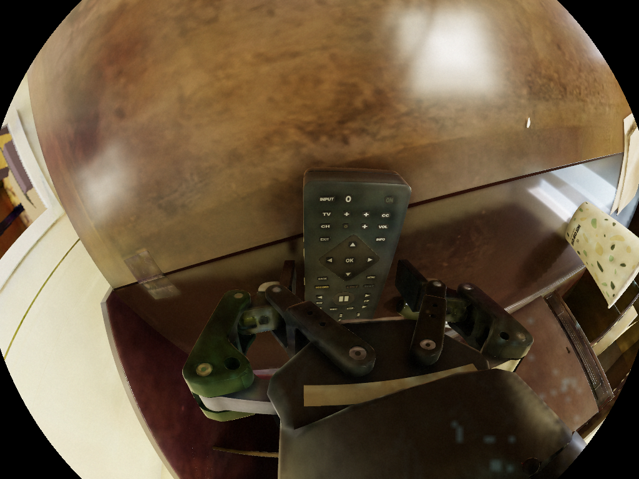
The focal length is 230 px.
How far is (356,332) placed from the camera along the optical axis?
0.087 m

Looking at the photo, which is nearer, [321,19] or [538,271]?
[321,19]

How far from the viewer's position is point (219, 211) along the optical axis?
0.147 metres

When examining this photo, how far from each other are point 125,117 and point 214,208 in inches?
3.95

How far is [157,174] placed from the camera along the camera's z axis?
13.1cm

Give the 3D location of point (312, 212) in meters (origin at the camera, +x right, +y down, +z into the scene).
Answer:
(-0.003, -0.013, 0.116)

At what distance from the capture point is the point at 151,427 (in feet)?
0.526

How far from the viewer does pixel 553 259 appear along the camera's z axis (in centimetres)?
20.1

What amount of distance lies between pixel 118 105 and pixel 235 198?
0.393 ft

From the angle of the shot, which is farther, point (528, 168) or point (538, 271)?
point (538, 271)

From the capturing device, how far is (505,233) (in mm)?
167

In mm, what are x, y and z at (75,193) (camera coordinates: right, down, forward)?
(-232, -44, 131)

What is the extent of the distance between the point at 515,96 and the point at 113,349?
17.55 inches

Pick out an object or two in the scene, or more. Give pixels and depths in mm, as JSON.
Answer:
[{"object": "black remote control", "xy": [336, 212], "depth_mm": 116}, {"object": "coffee cup", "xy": [579, 229], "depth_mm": 146}]

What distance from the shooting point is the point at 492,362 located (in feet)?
0.225

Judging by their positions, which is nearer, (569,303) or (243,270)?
(243,270)

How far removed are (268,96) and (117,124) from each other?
0.389 feet

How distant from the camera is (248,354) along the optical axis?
0.895 feet
